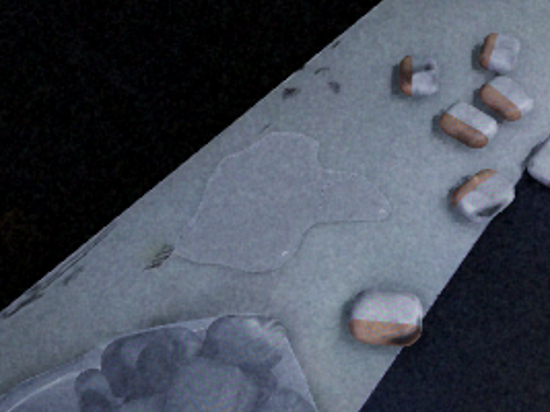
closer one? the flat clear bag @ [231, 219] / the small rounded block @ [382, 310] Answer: the small rounded block
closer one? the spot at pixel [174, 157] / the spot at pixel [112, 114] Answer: the spot at pixel [174, 157]
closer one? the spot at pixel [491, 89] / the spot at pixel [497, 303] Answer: the spot at pixel [497, 303]
